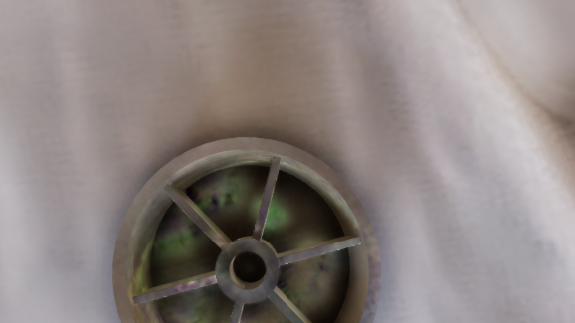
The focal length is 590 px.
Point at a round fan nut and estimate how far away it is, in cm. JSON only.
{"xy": [223, 303], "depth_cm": 13.0}
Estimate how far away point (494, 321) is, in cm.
13.3
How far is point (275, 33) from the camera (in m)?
0.139
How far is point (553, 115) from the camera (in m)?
0.137
